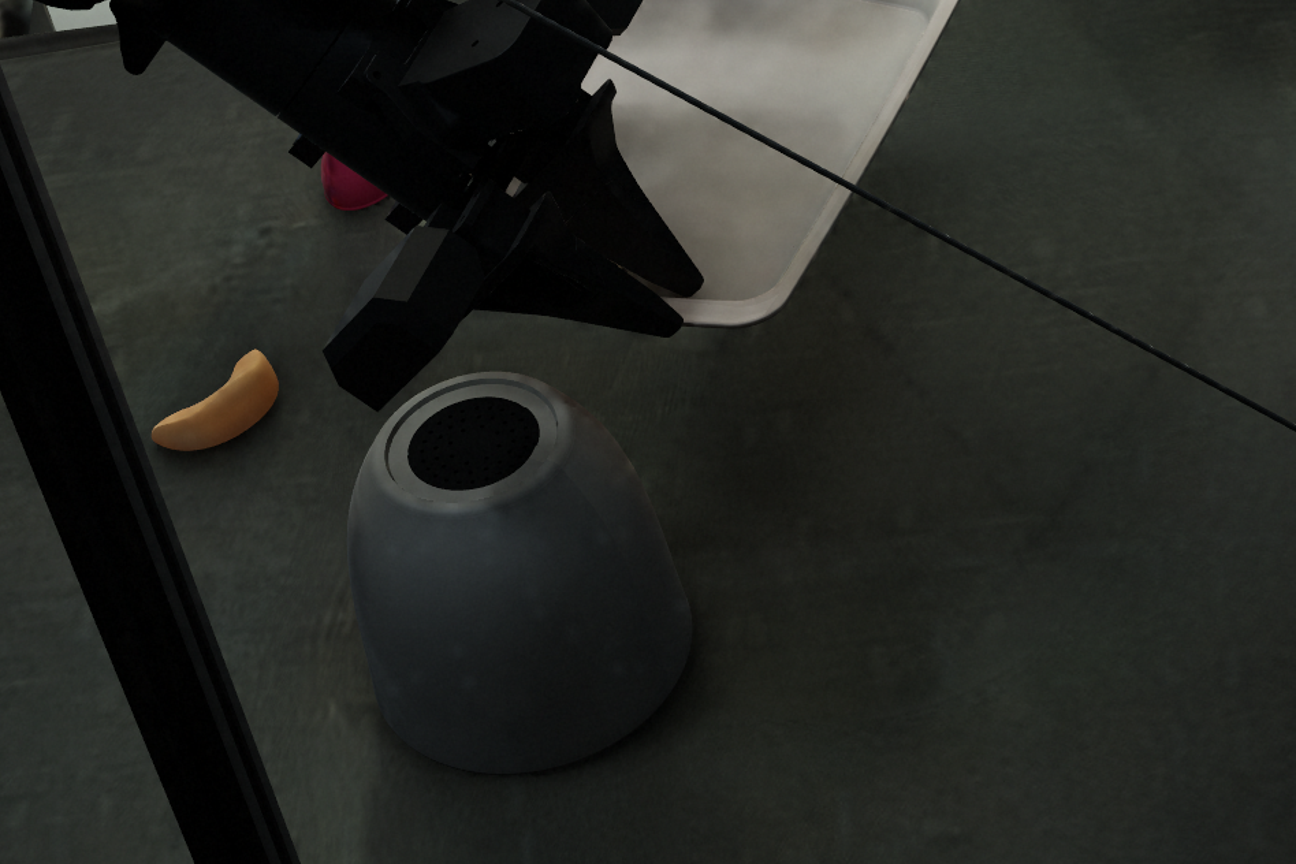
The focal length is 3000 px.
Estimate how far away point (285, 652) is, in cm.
117.2
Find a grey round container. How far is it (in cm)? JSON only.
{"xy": [511, 558], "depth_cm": 105.5}
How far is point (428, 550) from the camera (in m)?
1.057
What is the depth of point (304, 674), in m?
1.161
